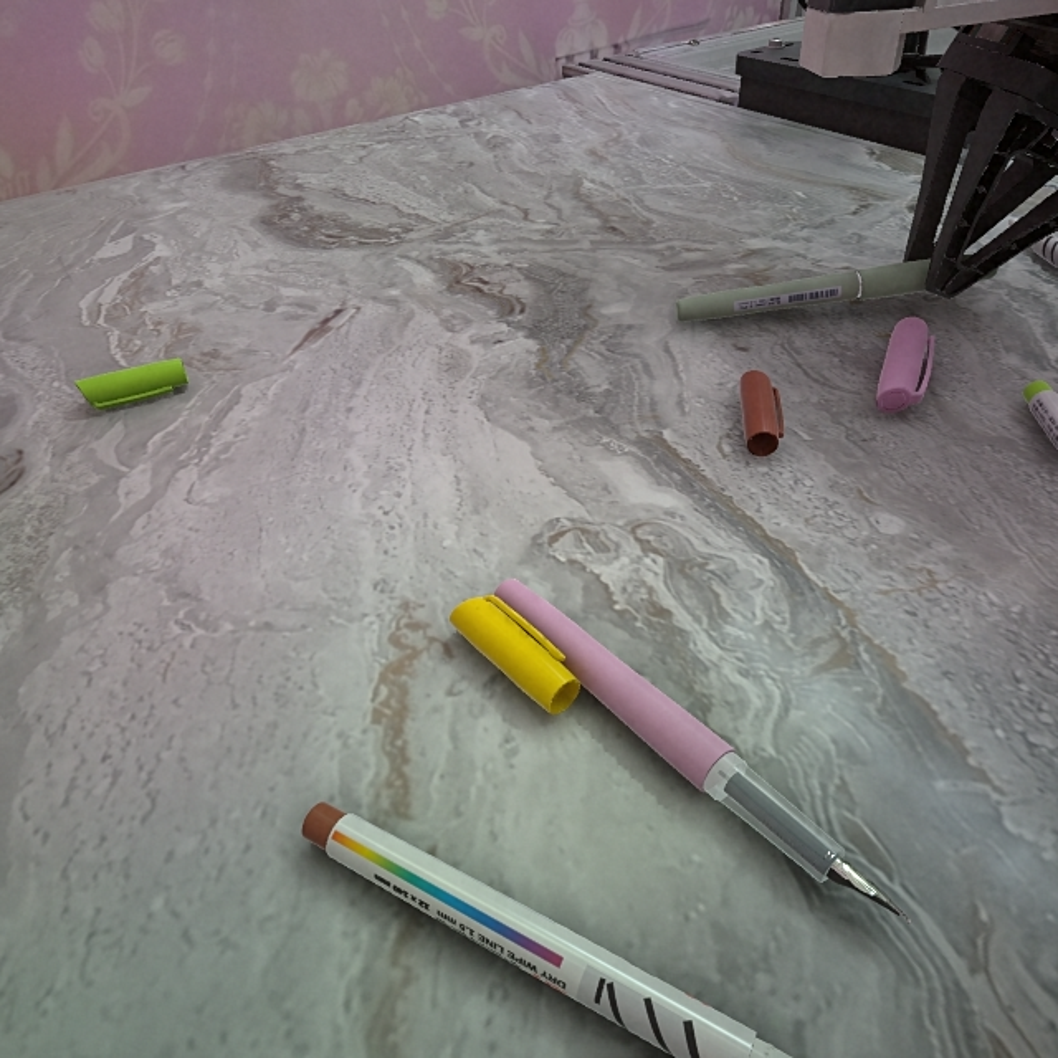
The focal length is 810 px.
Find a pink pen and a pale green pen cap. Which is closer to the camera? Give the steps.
Pink pen: at (802, 835), depth ≈ 16.8 cm
Pale green pen cap: at (911, 275), depth ≈ 35.2 cm
Comparison: 16.8 < 35.2
Closer: pink pen
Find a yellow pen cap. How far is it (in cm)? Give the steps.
Pixel: (491, 624)
Endpoints: (465, 602), (574, 700)
Size in the image = √((574 - 465)² + (700 - 602)²) = 147 px
Actual size ≈ 4.0 cm
Depth = focal length × actual size / size in the image = 810 × 4.0 / 147 = 22.0 cm
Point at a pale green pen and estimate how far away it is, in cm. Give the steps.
Pixel: (822, 285)
Endpoints: (675, 310), (861, 284)
Size in the image = √((861 - 675)² + (310 - 284)²) = 188 px
Actual size ≈ 8.1 cm
Depth = focal length × actual size / size in the image = 810 × 8.1 / 188 = 34.9 cm
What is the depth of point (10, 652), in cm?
23.4
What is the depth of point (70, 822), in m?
0.191
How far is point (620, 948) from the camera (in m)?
0.163
